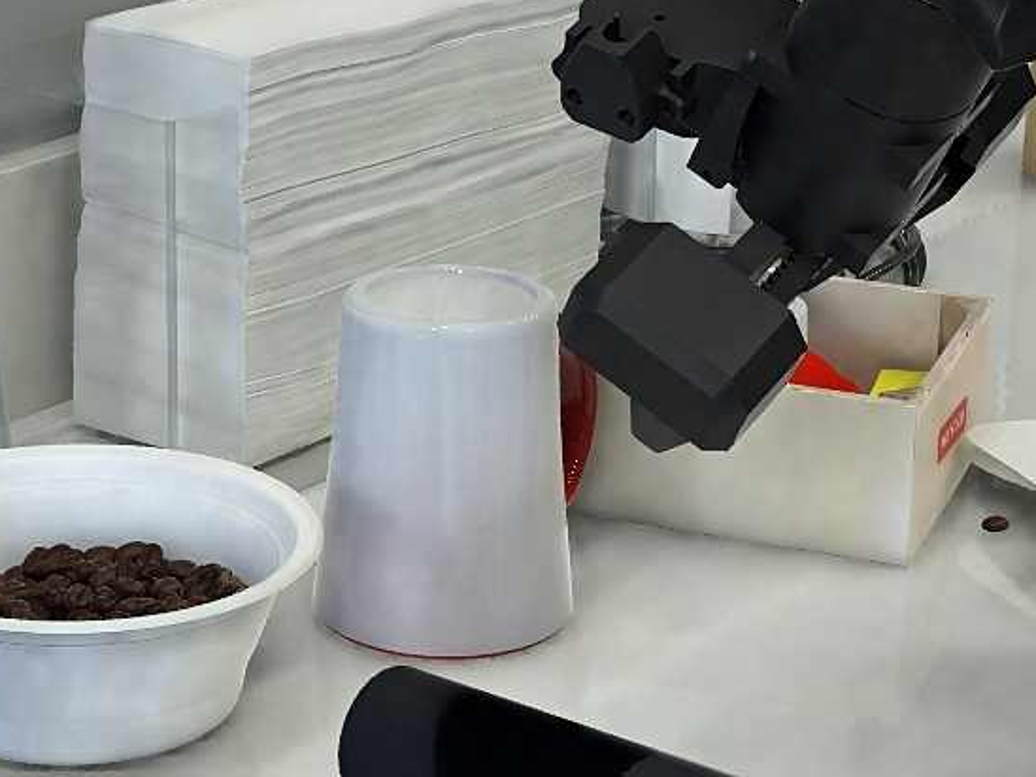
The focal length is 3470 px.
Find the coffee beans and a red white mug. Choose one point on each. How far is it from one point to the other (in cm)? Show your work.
Coffee beans: pixel (172, 579), depth ≈ 112.5 cm
Red white mug: pixel (465, 446), depth ≈ 113.3 cm
Offset across the image ≈ 10.4 cm
Depth offset = 113.3 - 112.5 = 0.8 cm
Distance = sqrt(offset across the image^2 + depth offset^2) = sqrt(10.4^2 + 0.8^2) = 10.4 cm
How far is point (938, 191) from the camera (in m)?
1.08
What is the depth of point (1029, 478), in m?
1.25
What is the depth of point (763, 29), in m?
1.01
